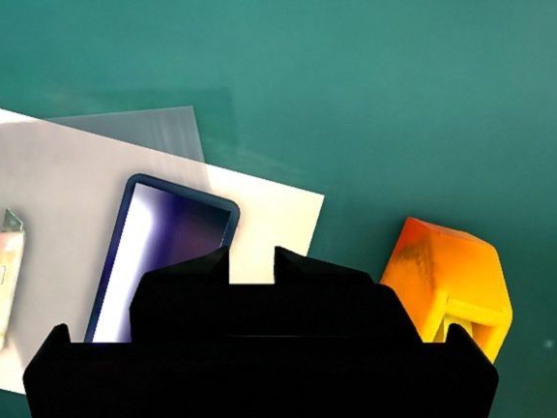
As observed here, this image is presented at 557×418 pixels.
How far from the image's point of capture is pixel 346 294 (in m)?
0.114

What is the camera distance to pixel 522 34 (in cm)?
31.1

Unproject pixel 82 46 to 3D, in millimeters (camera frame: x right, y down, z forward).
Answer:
(-133, -110, 282)

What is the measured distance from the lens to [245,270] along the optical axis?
0.318 m

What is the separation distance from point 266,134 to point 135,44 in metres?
0.108

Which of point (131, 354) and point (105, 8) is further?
point (105, 8)

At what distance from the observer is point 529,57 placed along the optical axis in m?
0.314

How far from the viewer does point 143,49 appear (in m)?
0.287

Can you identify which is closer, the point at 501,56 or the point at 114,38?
the point at 114,38

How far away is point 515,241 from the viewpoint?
1.107 feet

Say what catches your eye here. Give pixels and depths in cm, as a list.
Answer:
- white utility knife (7,266): 28.8 cm

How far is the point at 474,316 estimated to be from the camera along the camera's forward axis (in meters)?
0.256

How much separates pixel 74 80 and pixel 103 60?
2.5 centimetres

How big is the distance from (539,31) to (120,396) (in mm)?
348

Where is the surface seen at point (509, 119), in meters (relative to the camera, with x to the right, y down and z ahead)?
(0.163, -0.064, 0.321)

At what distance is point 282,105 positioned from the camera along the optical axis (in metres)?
0.303

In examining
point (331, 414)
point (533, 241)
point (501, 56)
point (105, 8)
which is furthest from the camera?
point (533, 241)

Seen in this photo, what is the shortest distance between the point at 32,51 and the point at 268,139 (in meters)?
0.172
